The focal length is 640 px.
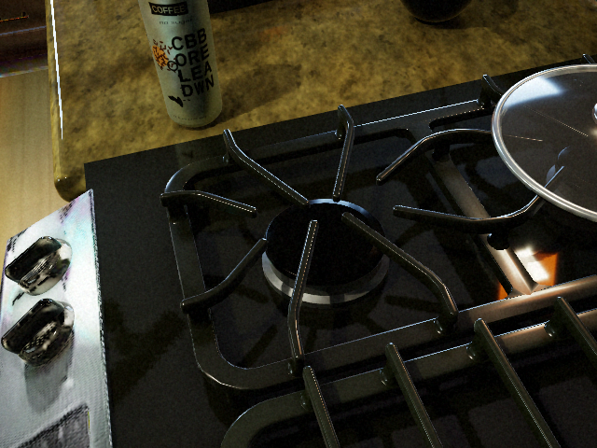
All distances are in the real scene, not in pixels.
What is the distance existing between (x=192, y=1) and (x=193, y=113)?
109mm

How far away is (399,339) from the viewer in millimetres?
412

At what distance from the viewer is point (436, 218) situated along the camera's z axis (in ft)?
1.479

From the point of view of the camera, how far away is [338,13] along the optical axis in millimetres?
767

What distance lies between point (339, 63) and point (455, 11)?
0.144 meters

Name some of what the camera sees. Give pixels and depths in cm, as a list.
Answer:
- tall drink can (188, 44): 55.7 cm
- stove knob (55, 320): 47.5 cm
- black stove (559, 333): 40.5 cm

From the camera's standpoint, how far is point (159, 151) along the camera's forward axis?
0.601m

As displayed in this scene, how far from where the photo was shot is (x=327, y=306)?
18.26 inches

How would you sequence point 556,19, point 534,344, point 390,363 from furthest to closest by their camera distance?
1. point 556,19
2. point 534,344
3. point 390,363

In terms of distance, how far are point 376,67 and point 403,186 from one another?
18.7 cm

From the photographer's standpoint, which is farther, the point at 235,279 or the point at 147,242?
the point at 147,242

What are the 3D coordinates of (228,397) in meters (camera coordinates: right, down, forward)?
(-0.045, 0.111, 0.410)

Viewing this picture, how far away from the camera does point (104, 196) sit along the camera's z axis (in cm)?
56.2

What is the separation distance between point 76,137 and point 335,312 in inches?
12.83

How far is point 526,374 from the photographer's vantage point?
0.426 meters

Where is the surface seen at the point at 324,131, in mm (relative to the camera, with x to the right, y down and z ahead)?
(25, -89, 611)

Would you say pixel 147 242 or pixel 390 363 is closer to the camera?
pixel 390 363

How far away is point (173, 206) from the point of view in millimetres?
484
